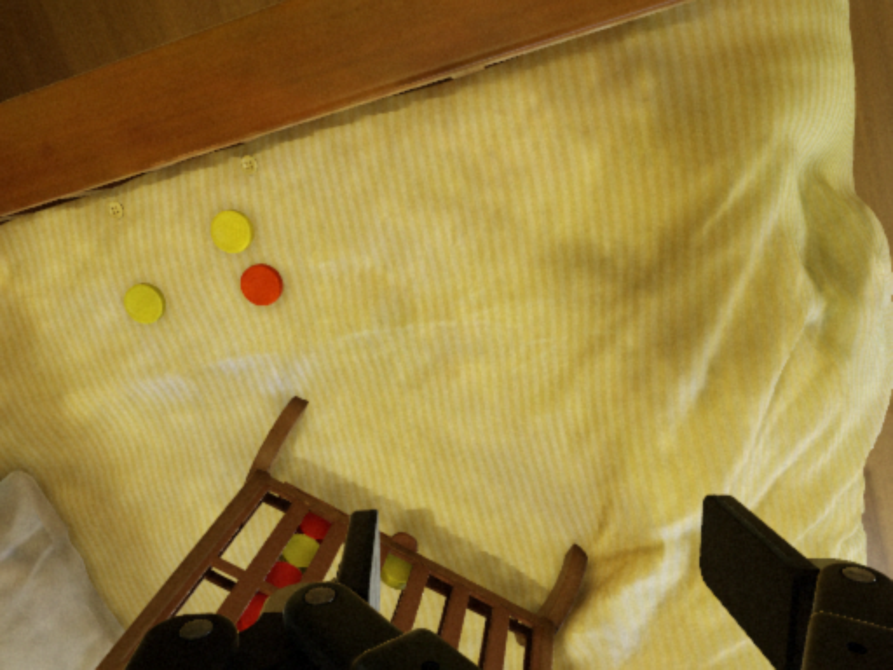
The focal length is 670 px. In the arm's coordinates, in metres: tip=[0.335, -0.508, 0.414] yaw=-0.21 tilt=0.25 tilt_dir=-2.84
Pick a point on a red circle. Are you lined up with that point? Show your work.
Red circle: pixel (262, 283)
Where the gripper would land: (551, 276)
Gap right in the image ≈ -0.215 m
Gap up in the image ≈ -0.013 m
Image right, in the arm's axes = (cos(yaw), sin(yaw)) = (cos(-0.21), sin(-0.21)) = (0.978, -0.208)
Image up, in the arm's axes = (-sin(yaw), cos(yaw)) = (0.208, 0.978)
Move = gap right × image right + gap up × image up = -0.215 × (0.978, -0.208) + (-0.013) × (0.208, 0.978) = (-0.213, 0.032) m
New position = tip + move = (0.335, -0.508) + (-0.213, 0.032) = (0.122, -0.476) m
Distance to move = √((-0.213)² + 0.032²) = 0.215 m
Lined up (within 0.02 m)? 0.215 ≥ 0.02, so no
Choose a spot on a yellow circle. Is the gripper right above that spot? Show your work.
Yellow circle: pixel (229, 238)
Where the gripper would land: (551, 276)
Gap right in the image ≈ -0.238 m
Gap up in the image ≈ 0.021 m
Image right, in the arm's axes = (cos(yaw), sin(yaw)) = (cos(-0.21), sin(-0.21)) = (0.978, -0.208)
Image up, in the arm's axes = (-sin(yaw), cos(yaw)) = (0.208, 0.978)
Move = gap right × image right + gap up × image up = -0.238 × (0.978, -0.208) + 0.021 × (0.208, 0.978) = (-0.228, 0.070) m
New position = tip + move = (0.335, -0.508) + (-0.228, 0.070) = (0.107, -0.438) m
Distance to move = √((-0.228)² + 0.070²) = 0.239 m
Lined up (within 0.02 m)? 0.239 ≥ 0.02, so no
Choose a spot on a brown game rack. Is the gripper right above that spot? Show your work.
Brown game rack: pixel (210, 550)
Where the gripper would land: (551, 276)
Gap right in the image ≈ -0.213 m
Gap up in the image ≈ -0.167 m
Image right, in the arm's axes = (cos(yaw), sin(yaw)) = (cos(-0.21), sin(-0.21)) = (0.978, -0.208)
Image up, in the arm's axes = (-sin(yaw), cos(yaw)) = (0.208, 0.978)
Move = gap right × image right + gap up × image up = -0.213 × (0.978, -0.208) + (-0.167) × (0.208, 0.978) = (-0.243, -0.119) m
New position = tip + move = (0.335, -0.508) + (-0.243, -0.119) = (0.092, -0.627) m
Distance to move = √((-0.243)² + (-0.119)²) = 0.271 m
Lined up (within 0.02 m)? 0.271 ≥ 0.02, so no
